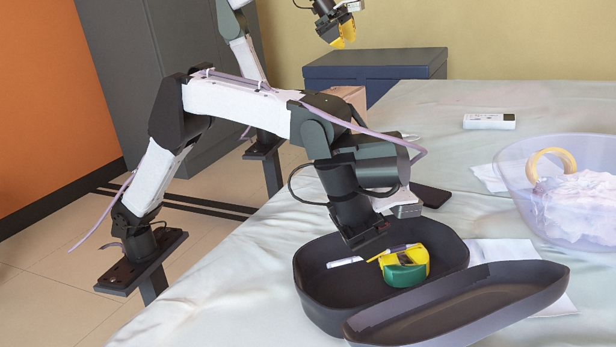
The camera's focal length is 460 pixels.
Compared with the yellow-orange tape roll at (566, 158), is the surface at (283, 306) farther from the camera? Answer: no
How far away from the viewer does the white power bank at (478, 121) sit? Answer: Maybe 54.7 in.
what is distance of the surface at (450, 169) to the camera Answer: Approximately 46.5 in.
The surface at (184, 195) closer than 62 in to the lens? Answer: no
how far away is the surface at (511, 257) from the camera in this shot Answer: Somewhere near 32.8 in.
Is the surface at (380, 141) nearer to the camera than the surface at (171, 234), or the other way round? Answer: Going with the surface at (380, 141).
